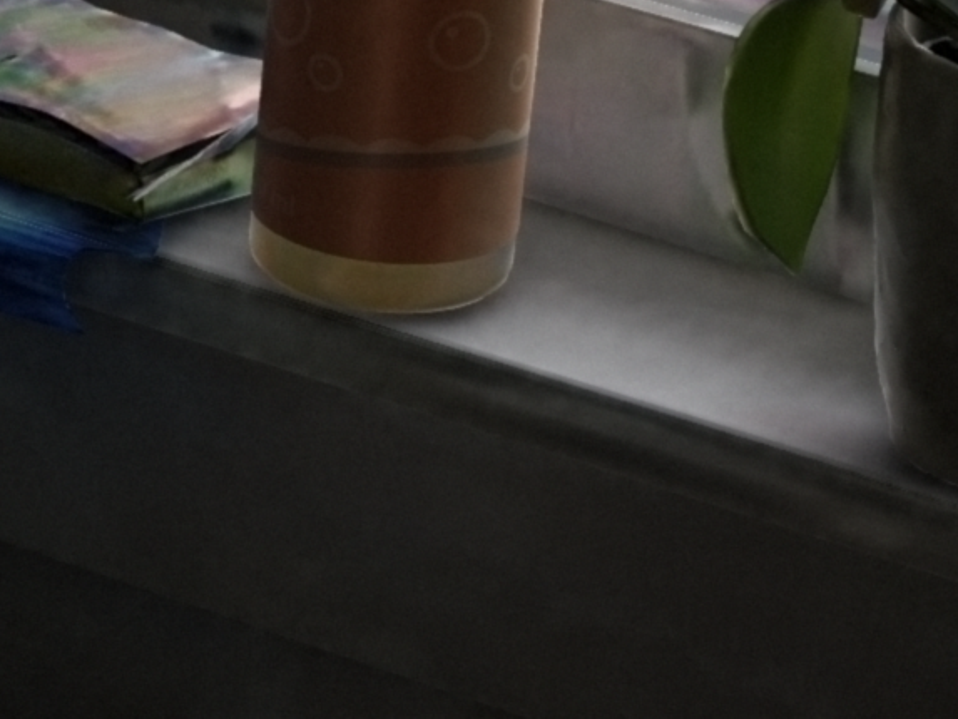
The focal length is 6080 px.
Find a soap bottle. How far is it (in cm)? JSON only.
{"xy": [435, 87], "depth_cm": 148.1}
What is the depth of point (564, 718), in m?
1.52
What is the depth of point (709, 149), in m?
1.56
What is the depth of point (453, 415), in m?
1.50
